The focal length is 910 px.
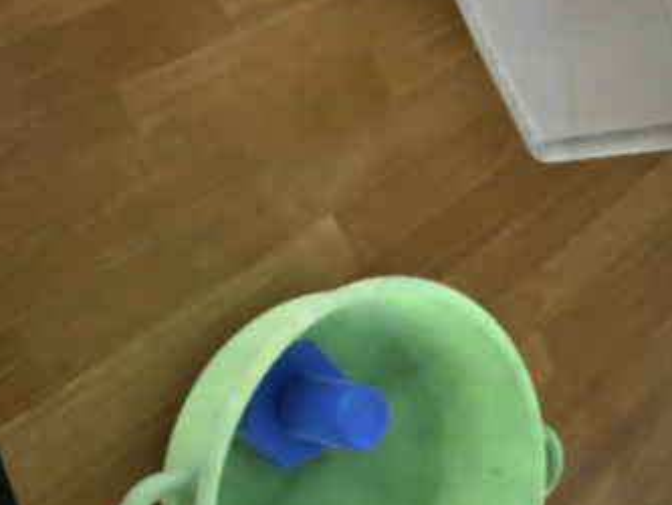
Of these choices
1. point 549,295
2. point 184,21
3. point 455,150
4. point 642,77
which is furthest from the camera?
point 549,295

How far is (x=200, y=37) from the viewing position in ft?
1.123

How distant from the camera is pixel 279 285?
361 mm

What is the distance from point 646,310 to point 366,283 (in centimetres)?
24.4

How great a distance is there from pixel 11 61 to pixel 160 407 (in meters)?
0.129

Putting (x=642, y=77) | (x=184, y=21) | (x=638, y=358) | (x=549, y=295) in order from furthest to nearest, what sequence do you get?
(x=638, y=358) → (x=549, y=295) → (x=184, y=21) → (x=642, y=77)

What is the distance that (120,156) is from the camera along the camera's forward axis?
0.324 m

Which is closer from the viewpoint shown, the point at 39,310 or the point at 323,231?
the point at 39,310

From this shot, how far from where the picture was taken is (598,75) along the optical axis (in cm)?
32.0

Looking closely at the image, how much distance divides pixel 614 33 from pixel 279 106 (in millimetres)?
131

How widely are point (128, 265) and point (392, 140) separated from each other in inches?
5.16

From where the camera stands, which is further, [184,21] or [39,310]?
[184,21]

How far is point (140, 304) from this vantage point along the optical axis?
327mm

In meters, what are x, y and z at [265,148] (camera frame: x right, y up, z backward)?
(-0.028, 0.041, -0.358)

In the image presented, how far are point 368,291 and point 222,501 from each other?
3.89 inches

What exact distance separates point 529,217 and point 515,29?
131mm

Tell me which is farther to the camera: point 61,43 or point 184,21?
point 184,21

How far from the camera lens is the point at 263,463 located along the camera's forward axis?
0.352 m

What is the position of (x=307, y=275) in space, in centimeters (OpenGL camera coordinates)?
(-1.1, -0.9, -36.8)

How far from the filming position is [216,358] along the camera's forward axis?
32.5cm

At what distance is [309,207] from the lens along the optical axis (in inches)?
14.54

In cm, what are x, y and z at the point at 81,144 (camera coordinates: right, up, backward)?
(-8.7, 3.7, -31.6)

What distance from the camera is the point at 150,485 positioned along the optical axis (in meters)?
0.281
